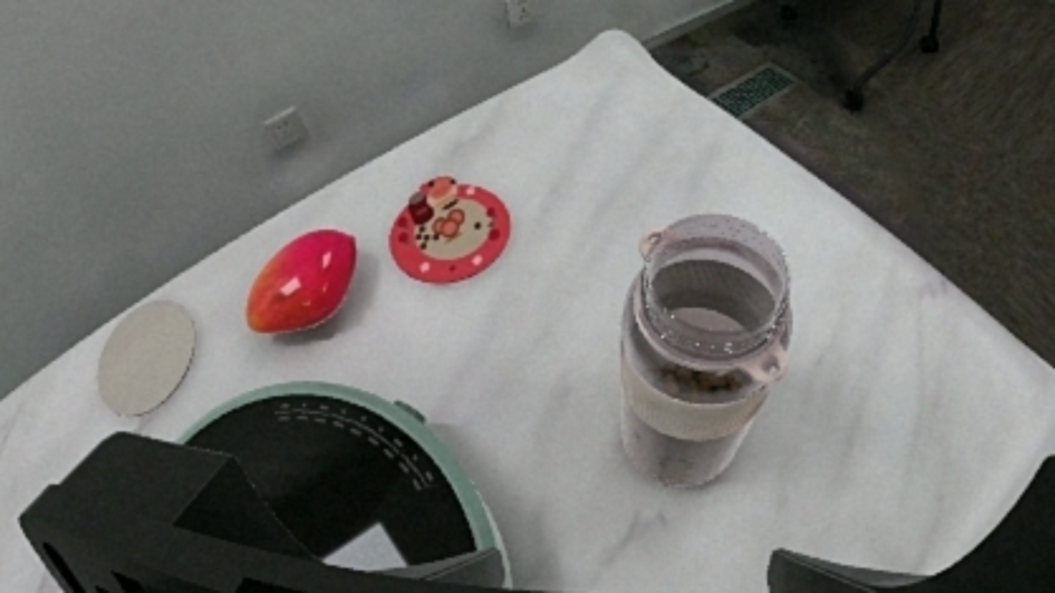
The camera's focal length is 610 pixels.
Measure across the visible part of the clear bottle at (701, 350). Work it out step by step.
Physical size: about 7.6 cm
Opposite edges: (620, 350), (786, 350)
Apparent size = 786 - 620 = 166 px
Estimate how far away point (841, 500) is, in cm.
37.3
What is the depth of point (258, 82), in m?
1.13
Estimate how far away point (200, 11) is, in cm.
94.3
